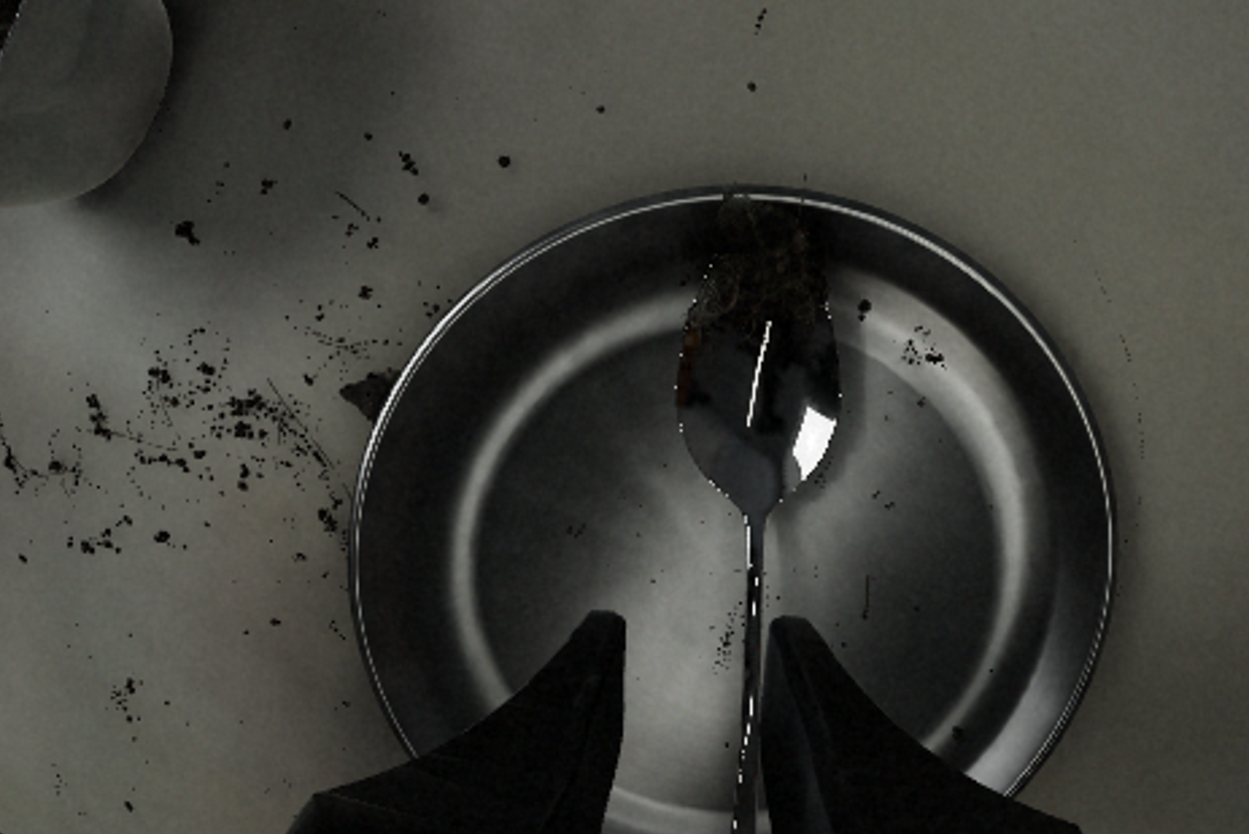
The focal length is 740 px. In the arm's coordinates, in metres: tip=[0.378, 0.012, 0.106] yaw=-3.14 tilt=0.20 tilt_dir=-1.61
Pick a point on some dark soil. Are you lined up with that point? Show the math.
Dark soil: at (762, 246)
Where the gripper would land: (695, 555)
Gap right in the picture ≈ 0.011 m
Gap up in the picture ≈ 0.077 m
Picture right, in the arm's axes = (cos(yaw), sin(yaw)) = (cos(-3.14), sin(-3.14)) = (-1.000, -0.002)
Picture up, in the arm's axes = (-sin(yaw), cos(yaw)) = (0.002, -1.000)
Move = gap right * picture right + gap up * picture up = 0.011 * (-1.000, -0.002) + 0.077 * (0.002, -1.000) = (-0.011, -0.077) m
New position = tip + move = (0.378, 0.012) + (-0.011, -0.077) = (0.367, -0.065) m
Length of the move = sqrt((-0.011)^2 + (-0.077)^2) = 0.078 m
Lined up (within 0.02 m)? 0.078 >= 0.02, so no
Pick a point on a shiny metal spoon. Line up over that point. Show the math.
Shiny metal spoon: at (775, 422)
Where the gripper would land: (695, 555)
Gap right in the picture ≈ 0.018 m
Gap up in the picture ≈ 0.036 m
Picture right, in the arm's axes = (cos(yaw), sin(yaw)) = (cos(-3.14), sin(-3.14)) = (-1.000, -0.002)
Picture up, in the arm's axes = (-sin(yaw), cos(yaw)) = (0.002, -1.000)
Move = gap right * picture right + gap up * picture up = 0.018 * (-1.000, -0.002) + 0.036 * (0.002, -1.000) = (-0.018, -0.036) m
New position = tip + move = (0.378, 0.012) + (-0.018, -0.036) = (0.360, -0.024) m
Length of the move = sqrt((-0.018)^2 + (-0.036)^2) = 0.040 m
Lined up before the move (within 0.02 m)? 0.040 >= 0.02, so no
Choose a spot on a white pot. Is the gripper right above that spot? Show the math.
White pot: at (101, 101)
Where the gripper would land: (695, 555)
Gap right in the picture ≈ -0.170 m
Gap up in the picture ≈ 0.115 m
Picture right, in the arm's axes = (cos(yaw), sin(yaw)) = (cos(-3.14), sin(-3.14)) = (-1.000, -0.002)
Picture up, in the arm's axes = (-sin(yaw), cos(yaw)) = (0.002, -1.000)
Move = gap right * picture right + gap up * picture up = -0.170 * (-1.000, -0.002) + 0.115 * (0.002, -1.000) = (0.170, -0.115) m
New position = tip + move = (0.378, 0.012) + (0.170, -0.115) = (0.548, -0.103) m
Length of the move = sqrt(0.170^2 + (-0.115)^2) = 0.205 m
Lined up (within 0.02 m)? 0.205 >= 0.02, so no
